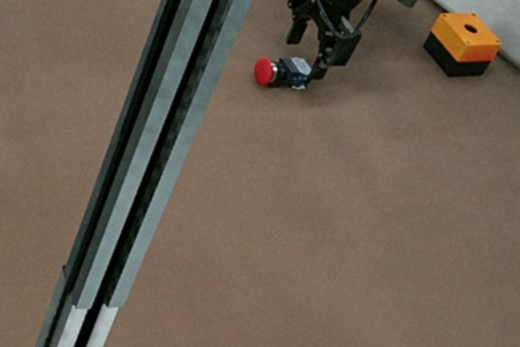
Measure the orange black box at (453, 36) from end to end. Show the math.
Physical size ≈ 11.1 cm
Edge pixels: (437, 18), (484, 71)
Apparent size = sqrt((484 - 437)^2 + (71 - 18)^2) = 71 px
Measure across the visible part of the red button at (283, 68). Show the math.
Physical size ≈ 3.8 cm
Edge pixels: (282, 85), (284, 57)
Apparent size = sqrt((284 - 282)^2 + (85 - 57)^2) = 28 px
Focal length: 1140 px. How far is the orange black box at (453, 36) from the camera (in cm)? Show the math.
Distance from the camera = focal length * physical size / apparent size = 1140 * 11.1 / 71 = 178.2 cm
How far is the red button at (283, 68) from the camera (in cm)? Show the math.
Distance from the camera = focal length * physical size / apparent size = 1140 * 3.8 / 28 = 154.7 cm
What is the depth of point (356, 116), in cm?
160.1
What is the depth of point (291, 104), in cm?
157.8
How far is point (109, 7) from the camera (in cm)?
162.6
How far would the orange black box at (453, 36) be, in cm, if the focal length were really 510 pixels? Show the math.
Distance from the camera = focal length * physical size / apparent size = 510 * 11.1 / 71 = 79.7 cm
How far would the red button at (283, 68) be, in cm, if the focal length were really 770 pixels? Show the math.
Distance from the camera = focal length * physical size / apparent size = 770 * 3.8 / 28 = 104.5 cm
